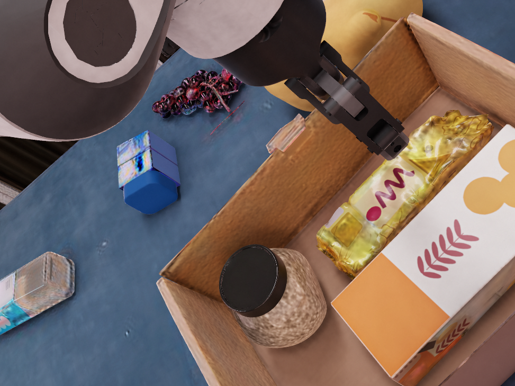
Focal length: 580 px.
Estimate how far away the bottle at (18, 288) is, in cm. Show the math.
Real span ≈ 7.2 cm
Edges: (10, 273), (35, 316)
Span in the image = √((35 - 10)² + (316 - 273)²) = 50 px
Depth = focal length · real span / span in the image = 580 · 7.2 / 50 = 83.5 cm
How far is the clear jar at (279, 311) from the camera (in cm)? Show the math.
Real span ≈ 9.2 cm
Edges: (259, 345), (309, 263)
Span in the image = √((309 - 259)² + (345 - 263)²) = 96 px
Depth = focal length · real span / span in the image = 580 · 9.2 / 96 = 55.6 cm
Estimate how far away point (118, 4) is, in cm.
23.2
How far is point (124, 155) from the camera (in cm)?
81.2
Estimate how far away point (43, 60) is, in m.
0.215
